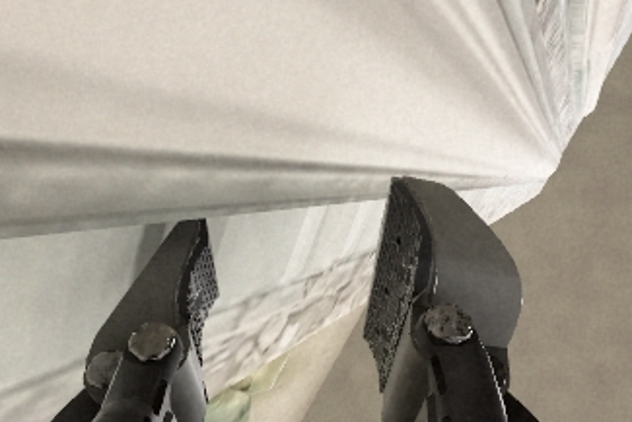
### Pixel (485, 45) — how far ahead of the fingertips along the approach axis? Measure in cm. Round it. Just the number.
11

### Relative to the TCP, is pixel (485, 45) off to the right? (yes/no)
yes

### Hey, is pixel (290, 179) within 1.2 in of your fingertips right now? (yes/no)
yes

